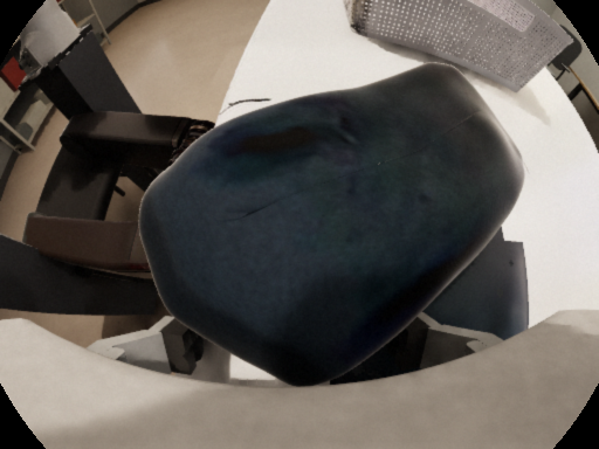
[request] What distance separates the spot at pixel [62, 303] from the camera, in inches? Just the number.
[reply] 12.9
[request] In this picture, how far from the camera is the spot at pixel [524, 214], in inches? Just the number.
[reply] 4.9
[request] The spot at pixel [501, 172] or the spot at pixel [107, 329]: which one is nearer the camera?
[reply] spot at pixel [501, 172]
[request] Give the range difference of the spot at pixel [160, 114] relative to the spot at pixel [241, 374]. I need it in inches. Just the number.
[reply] 39.6
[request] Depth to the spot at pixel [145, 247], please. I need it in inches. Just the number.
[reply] 2.4
